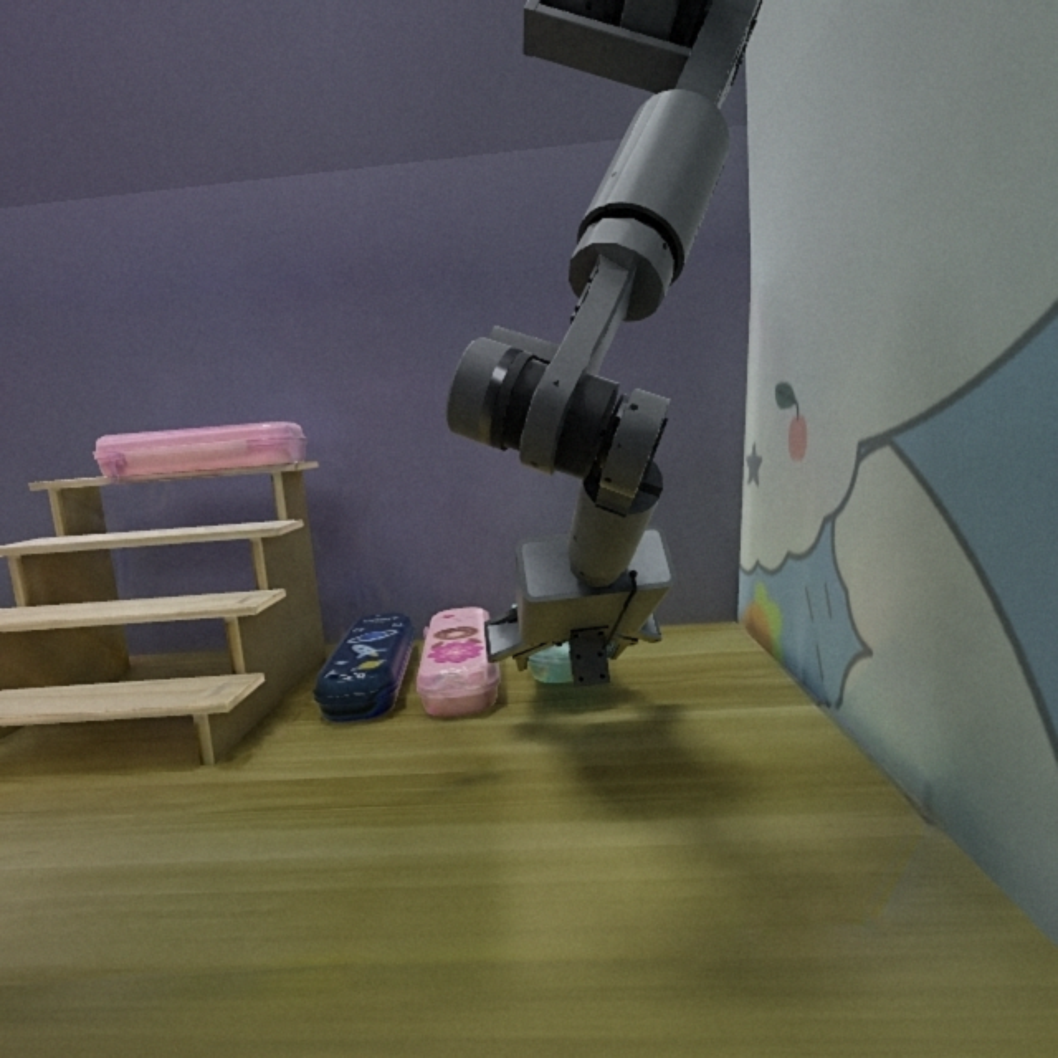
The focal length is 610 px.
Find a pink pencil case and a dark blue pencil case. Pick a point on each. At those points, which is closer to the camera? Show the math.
Pink pencil case: at (157, 443), depth ≈ 63.5 cm
Dark blue pencil case: at (354, 663), depth ≈ 57.0 cm
Comparison: 57.0 < 63.5
Answer: dark blue pencil case
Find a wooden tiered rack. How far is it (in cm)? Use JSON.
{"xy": [57, 670], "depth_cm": 63.6}
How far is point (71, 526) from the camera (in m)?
0.670
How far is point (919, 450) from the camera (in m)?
0.385
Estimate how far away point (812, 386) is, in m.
0.533
